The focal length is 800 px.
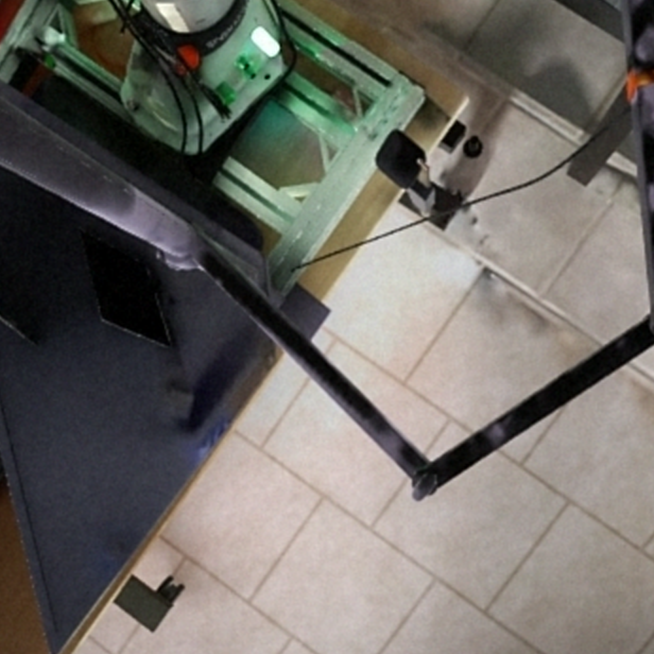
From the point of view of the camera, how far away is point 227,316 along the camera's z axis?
0.930m

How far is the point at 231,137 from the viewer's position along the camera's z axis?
41.06 inches

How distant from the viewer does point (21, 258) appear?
971mm

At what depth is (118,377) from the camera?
0.945m

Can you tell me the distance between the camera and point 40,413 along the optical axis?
3.136ft

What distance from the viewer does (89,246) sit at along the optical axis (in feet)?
3.049

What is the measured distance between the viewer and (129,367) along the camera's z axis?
94.3cm

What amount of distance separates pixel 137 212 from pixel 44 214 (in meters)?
0.464

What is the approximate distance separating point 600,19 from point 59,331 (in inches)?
31.20

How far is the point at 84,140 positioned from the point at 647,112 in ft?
2.082

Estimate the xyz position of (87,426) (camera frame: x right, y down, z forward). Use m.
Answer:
(-0.287, 0.121, 0.946)

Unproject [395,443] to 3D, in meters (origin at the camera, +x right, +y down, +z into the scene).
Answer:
(0.056, 0.098, 0.658)

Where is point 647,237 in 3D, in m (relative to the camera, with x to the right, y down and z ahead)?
(0.229, -0.062, 0.597)

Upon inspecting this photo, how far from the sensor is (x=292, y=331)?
0.673 meters

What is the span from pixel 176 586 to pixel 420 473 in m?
1.299

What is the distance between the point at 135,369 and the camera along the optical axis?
3.091 ft
